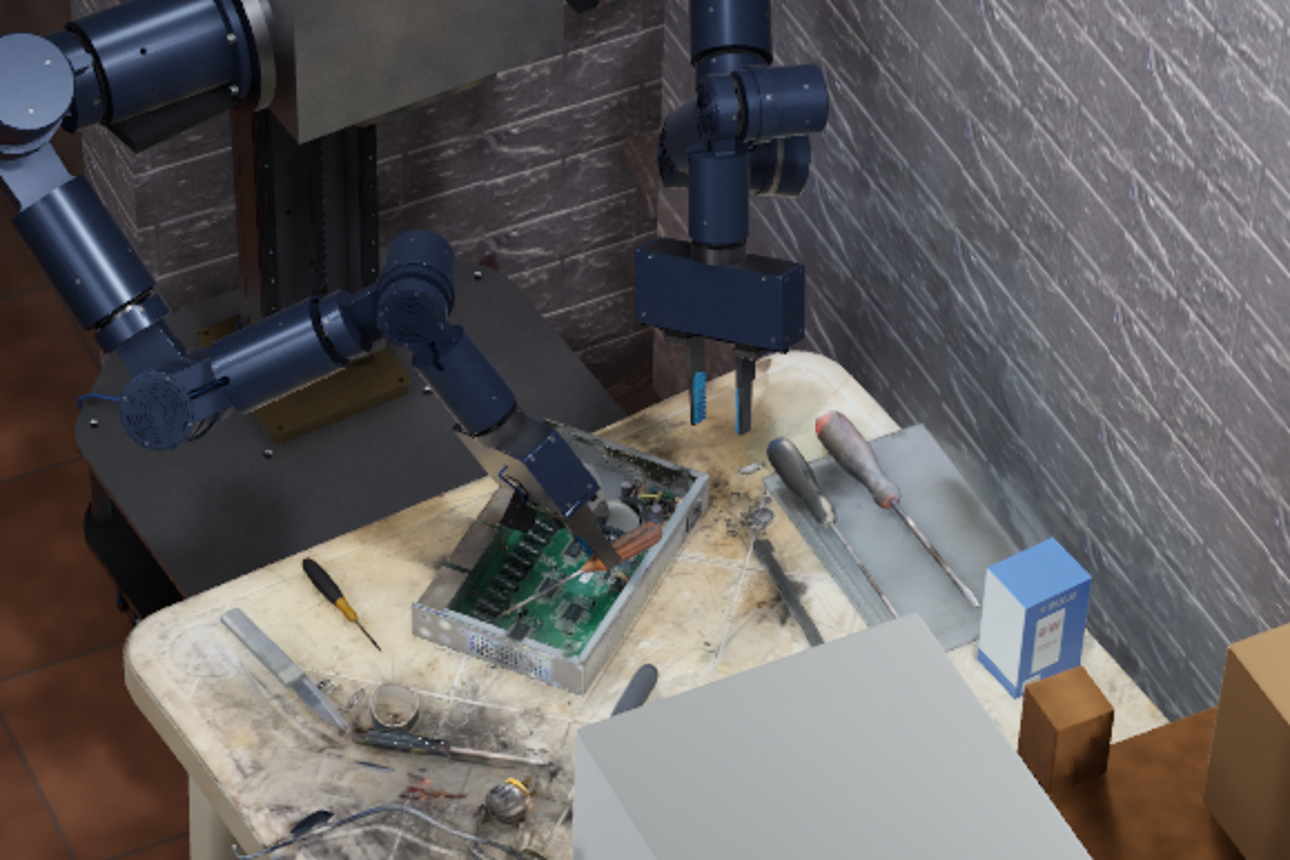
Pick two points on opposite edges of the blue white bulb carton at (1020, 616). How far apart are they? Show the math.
True span ~ 9.6 cm
Edges: (982, 612), (1084, 623)
Span in pixels = sqrt((1084 - 982)**2 + (623 - 612)**2) = 103 px
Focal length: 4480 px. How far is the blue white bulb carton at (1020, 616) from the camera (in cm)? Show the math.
Distance = focal length * true span / span in pixels = 4480 * 9.6 / 103 = 417.6 cm
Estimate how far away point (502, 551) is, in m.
4.32
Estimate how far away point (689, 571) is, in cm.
432.3
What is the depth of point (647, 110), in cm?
516.9
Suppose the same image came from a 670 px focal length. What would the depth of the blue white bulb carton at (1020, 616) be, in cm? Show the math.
Distance = focal length * true span / span in pixels = 670 * 9.6 / 103 = 62.4 cm
